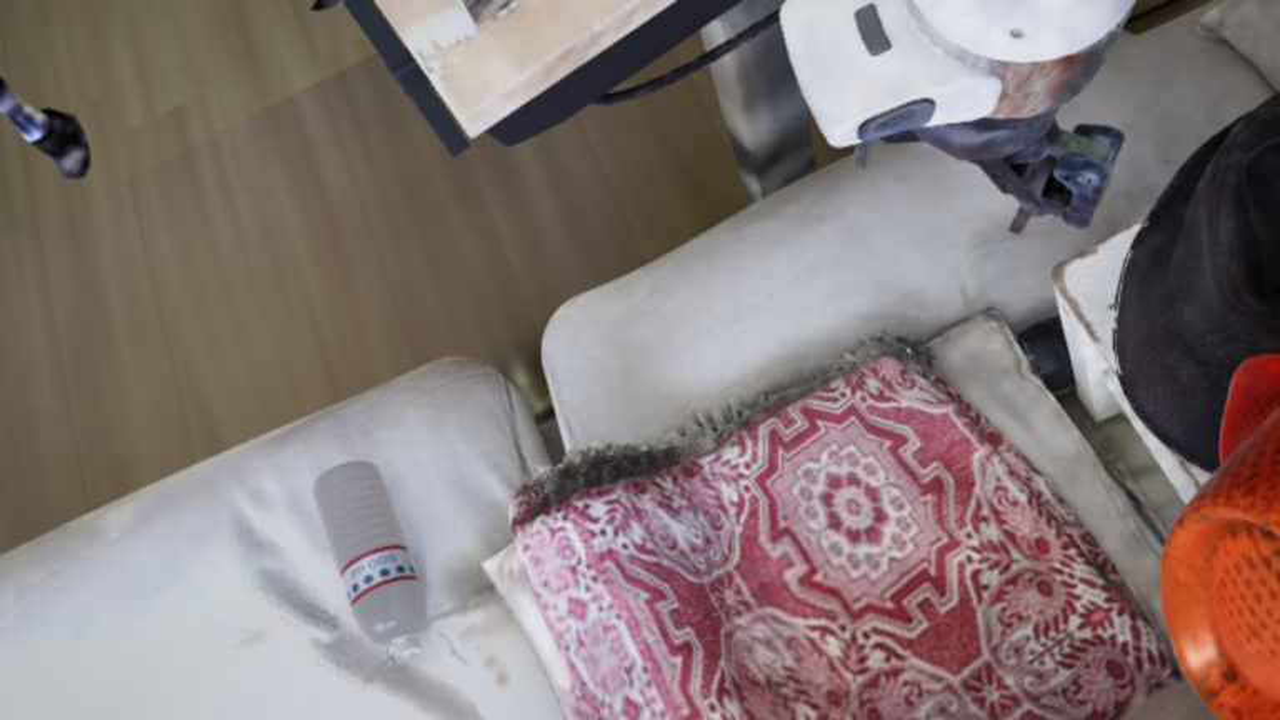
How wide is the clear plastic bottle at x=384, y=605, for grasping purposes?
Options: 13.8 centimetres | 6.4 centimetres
6.4 centimetres

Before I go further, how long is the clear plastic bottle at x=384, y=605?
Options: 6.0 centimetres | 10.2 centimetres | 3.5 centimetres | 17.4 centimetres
17.4 centimetres

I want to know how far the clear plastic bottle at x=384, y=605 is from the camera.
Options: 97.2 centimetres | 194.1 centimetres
97.2 centimetres

